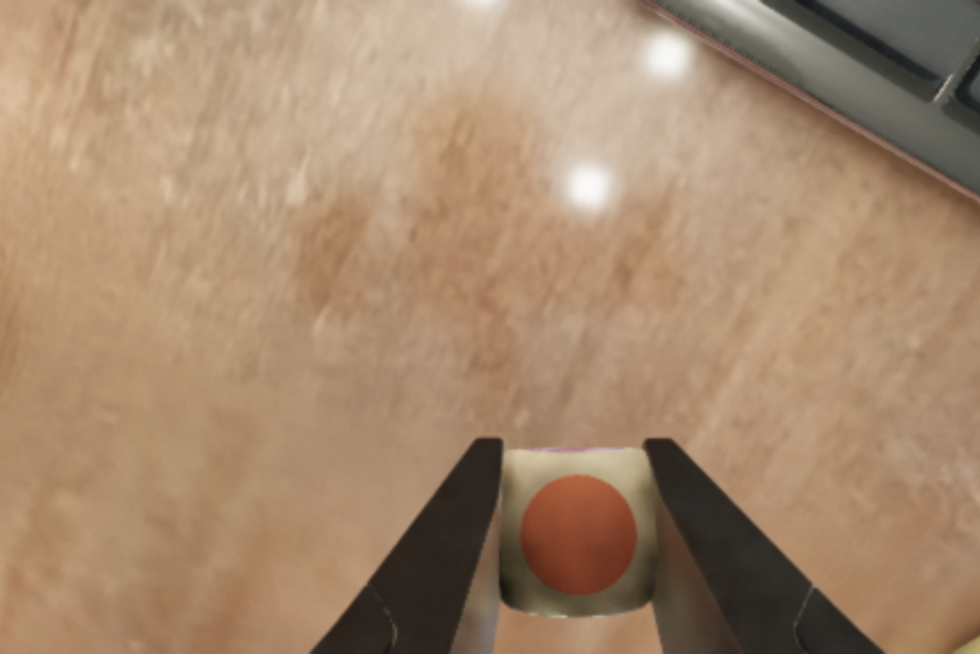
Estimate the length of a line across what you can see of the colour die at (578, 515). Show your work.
True size ≈ 2.1 cm
Opposite edges: (578, 447), (578, 617)
Size in pixels = 617 − 447 = 170 px
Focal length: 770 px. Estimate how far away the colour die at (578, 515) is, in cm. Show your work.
Distance from the camera = focal length × true size ÷ size in pixels = 770 × 2.1 ÷ 170 = 9.5 cm
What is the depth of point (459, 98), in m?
0.188
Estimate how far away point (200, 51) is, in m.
0.181
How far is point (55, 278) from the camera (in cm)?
19.4
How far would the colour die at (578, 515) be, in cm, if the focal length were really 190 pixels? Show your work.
Distance from the camera = focal length × true size ÷ size in pixels = 190 × 2.1 ÷ 170 = 2.3 cm
